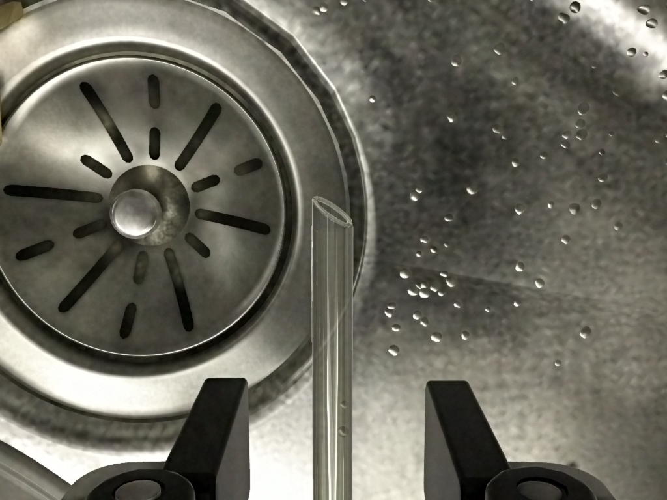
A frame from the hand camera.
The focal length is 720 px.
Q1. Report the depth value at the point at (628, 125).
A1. Maybe 17.6 cm.

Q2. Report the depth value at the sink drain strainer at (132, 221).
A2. Maybe 19.0 cm.

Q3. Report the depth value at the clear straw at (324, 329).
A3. Maybe 17.7 cm.

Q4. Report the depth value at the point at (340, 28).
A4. Maybe 17.4 cm.

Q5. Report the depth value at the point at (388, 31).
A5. Maybe 17.3 cm.

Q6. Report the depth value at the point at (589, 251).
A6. Maybe 18.2 cm.

